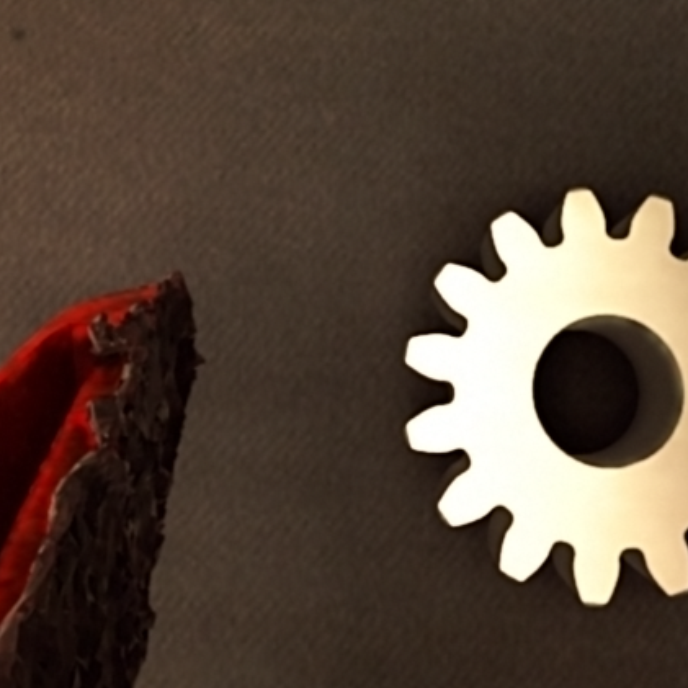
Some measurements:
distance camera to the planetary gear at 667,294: 5 inches.
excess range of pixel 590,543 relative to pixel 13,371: 2 inches.
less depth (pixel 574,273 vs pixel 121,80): Pixel 574,273.
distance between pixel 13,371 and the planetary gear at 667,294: 3 inches.
